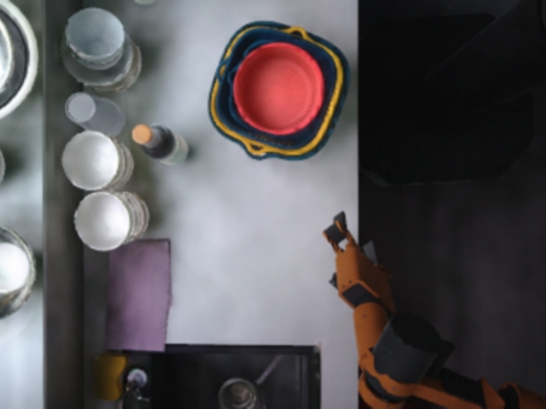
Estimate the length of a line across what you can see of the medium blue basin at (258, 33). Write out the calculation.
Real span ≈ 23.1 cm
Edge pixels: (216, 68), (329, 106)
Span in pixels = √((329 - 216)² + (106 - 68)²) = 119 px
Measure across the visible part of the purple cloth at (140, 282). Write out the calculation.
Real span ≈ 24.8 cm
Edge pixels: (136, 350), (143, 238)
Span in pixels = √((143 - 136)² + (350 - 238)²) = 112 px
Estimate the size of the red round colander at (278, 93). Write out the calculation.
Real span ≈ 17.4 cm
Edge pixels: (278, 42), (278, 134)
Span in pixels = 134 - 42 = 92 px
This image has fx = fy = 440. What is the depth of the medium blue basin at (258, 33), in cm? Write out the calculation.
Depth = focal length × real span / span in pixels = 440 × 23.1 / 119 = 85.4 cm
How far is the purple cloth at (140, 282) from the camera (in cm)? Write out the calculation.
Depth = focal length × real span / span in pixels = 440 × 24.8 / 112 = 97.4 cm
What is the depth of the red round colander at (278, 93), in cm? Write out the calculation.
Depth = focal length × real span / span in pixels = 440 × 17.4 / 92 = 83.2 cm
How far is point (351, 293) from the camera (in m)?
0.593
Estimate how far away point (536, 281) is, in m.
1.625
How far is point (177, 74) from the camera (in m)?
0.969
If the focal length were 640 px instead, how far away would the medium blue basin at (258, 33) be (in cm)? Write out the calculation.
Depth = focal length × real span / span in pixels = 640 × 23.1 / 119 = 124.2 cm
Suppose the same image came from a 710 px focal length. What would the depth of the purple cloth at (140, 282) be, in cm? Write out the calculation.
Depth = focal length × real span / span in pixels = 710 × 24.8 / 112 = 157.2 cm
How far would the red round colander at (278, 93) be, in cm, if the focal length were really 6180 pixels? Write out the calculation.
Depth = focal length × real span / span in pixels = 6180 × 17.4 / 92 = 1168.8 cm
